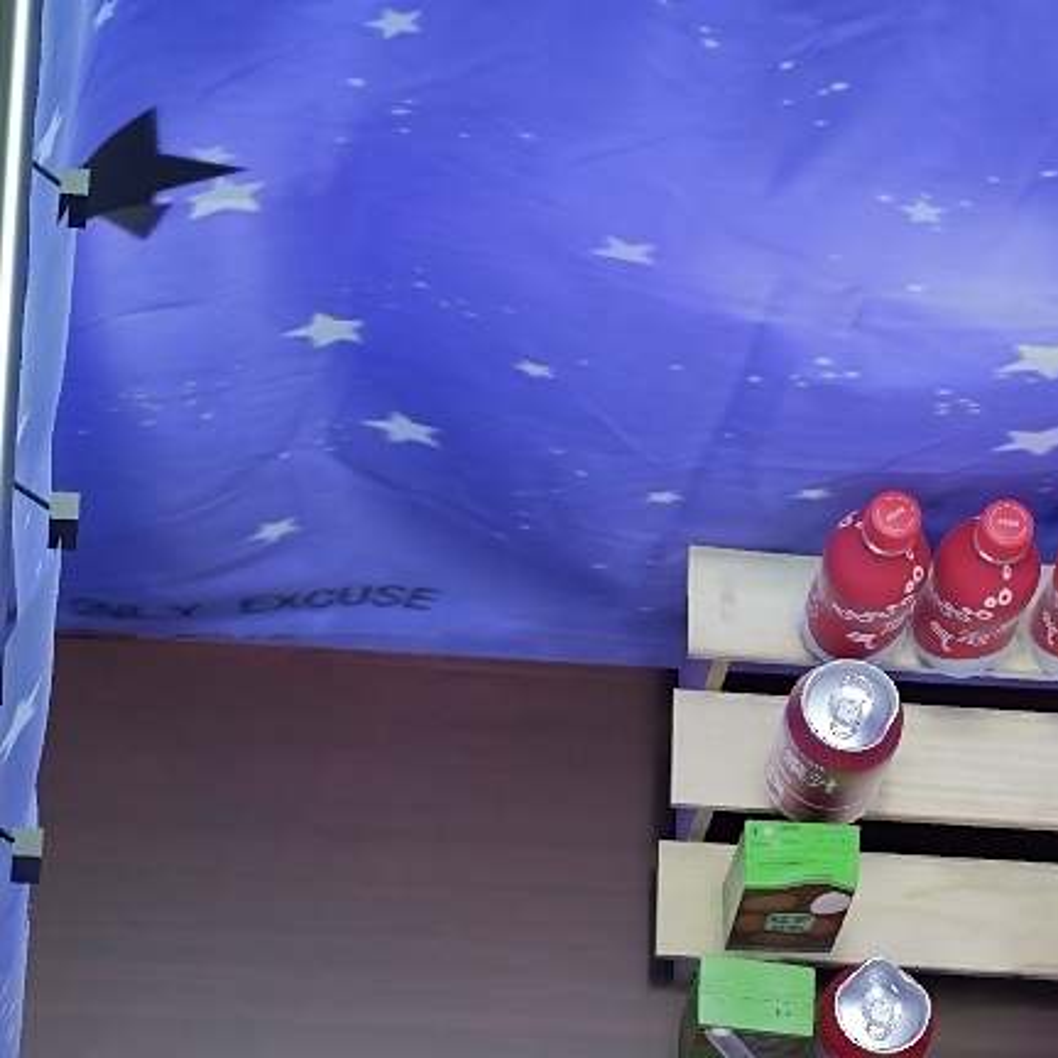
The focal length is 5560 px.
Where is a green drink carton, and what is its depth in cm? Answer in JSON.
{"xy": [802, 890], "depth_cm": 309.9}
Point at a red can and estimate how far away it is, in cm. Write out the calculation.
Position in the image: (826, 726)
Opposite edges: (779, 721), (889, 765)
Apparent size = sqrt((889 - 779)^2 + (765 - 721)^2) = 118 px
Physical size: about 6.6 cm
Depth = focal length * physical size / apparent size = 5560 * 6.6 / 118 = 311.0 cm
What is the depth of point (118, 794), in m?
3.214
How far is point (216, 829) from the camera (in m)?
3.216
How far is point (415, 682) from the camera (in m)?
3.274
